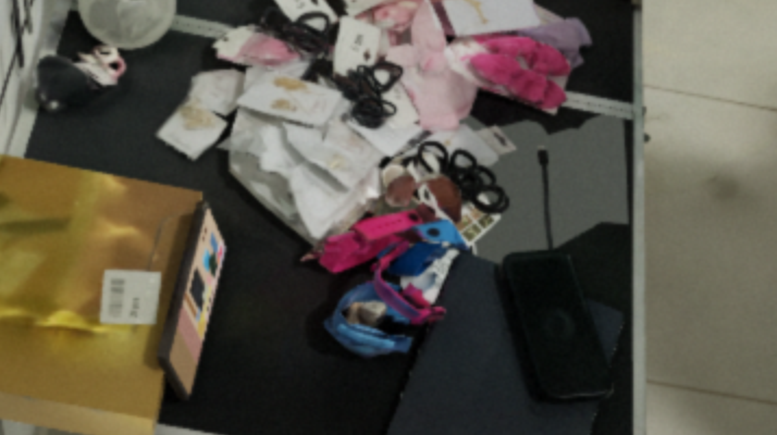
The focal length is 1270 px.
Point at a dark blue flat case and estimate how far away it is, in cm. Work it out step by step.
Pixel: (479, 412)
Endpoints: (415, 358), (591, 427)
Span in pixels = √((591 - 415)² + (427 - 358)²) = 189 px
True span ≈ 16.1 cm
Depth = focal length · true span / span in pixels = 1270 · 16.1 / 189 = 108.2 cm
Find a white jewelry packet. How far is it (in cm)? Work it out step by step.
Pixel: (303, 96)
Endpoints: (252, 87), (332, 111)
Span in pixels = √((332 - 252)² + (111 - 87)²) = 84 px
True span ≈ 8.3 cm
Depth = focal length · true span / span in pixels = 1270 · 8.3 / 84 = 125.5 cm
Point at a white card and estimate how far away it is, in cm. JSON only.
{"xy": [462, 11], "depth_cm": 126.1}
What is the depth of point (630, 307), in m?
1.168
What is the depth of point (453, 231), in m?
1.099
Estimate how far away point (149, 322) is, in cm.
103.6
